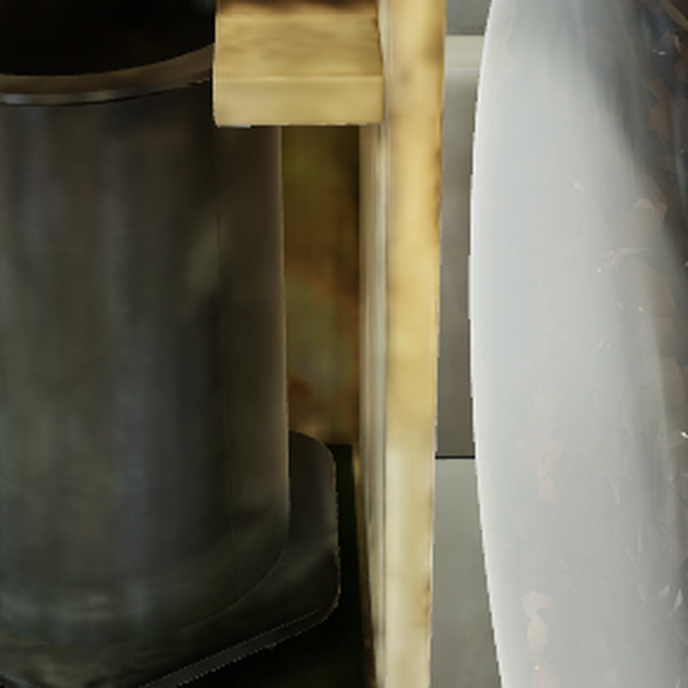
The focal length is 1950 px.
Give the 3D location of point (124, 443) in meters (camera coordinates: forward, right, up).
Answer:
(0.341, -0.038, -0.017)

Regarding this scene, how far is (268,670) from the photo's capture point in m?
0.387

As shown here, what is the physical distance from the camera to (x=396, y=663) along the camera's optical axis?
347 millimetres

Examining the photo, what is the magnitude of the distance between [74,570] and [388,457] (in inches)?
2.70

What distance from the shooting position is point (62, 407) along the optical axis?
33.6 cm

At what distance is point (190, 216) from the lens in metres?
0.324

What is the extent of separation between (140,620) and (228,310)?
6.4 cm

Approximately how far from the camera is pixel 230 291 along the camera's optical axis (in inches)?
13.32

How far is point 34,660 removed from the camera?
1.184 ft

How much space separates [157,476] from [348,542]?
0.084 metres

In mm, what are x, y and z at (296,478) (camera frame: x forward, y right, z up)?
(406, -10, -28)

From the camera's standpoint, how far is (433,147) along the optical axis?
29.1cm

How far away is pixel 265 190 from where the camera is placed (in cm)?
33.9
